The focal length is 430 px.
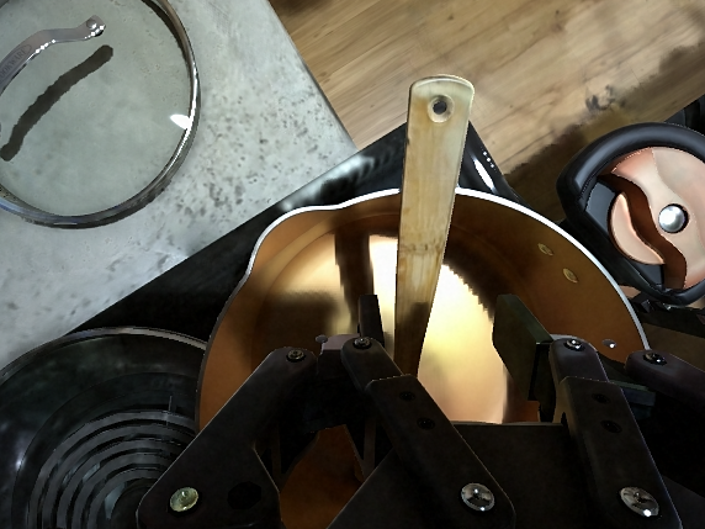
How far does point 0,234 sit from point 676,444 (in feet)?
1.63

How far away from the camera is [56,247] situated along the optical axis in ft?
1.27

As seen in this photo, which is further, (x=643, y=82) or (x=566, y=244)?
(x=643, y=82)

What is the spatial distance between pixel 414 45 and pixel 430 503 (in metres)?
1.33

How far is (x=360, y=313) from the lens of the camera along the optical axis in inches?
5.90

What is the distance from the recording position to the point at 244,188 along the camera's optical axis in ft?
1.27

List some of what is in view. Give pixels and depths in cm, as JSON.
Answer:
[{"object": "wooden spoon", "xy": [419, 204], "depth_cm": 20.2}]

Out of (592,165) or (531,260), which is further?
(531,260)

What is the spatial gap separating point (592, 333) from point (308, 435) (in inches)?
7.95

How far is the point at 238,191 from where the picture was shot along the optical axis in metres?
0.39

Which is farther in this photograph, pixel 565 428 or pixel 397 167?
pixel 397 167

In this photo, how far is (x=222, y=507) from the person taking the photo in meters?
0.07

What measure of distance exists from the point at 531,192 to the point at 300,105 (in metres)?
1.02

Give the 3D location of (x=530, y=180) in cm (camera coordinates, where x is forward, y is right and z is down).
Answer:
(123.7, 50.7, -23.9)

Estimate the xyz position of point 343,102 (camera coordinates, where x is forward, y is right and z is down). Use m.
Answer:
(1.224, -0.027, -0.461)

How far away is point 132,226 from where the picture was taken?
15.26 inches

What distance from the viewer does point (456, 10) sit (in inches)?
47.86

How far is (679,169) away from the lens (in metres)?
0.19
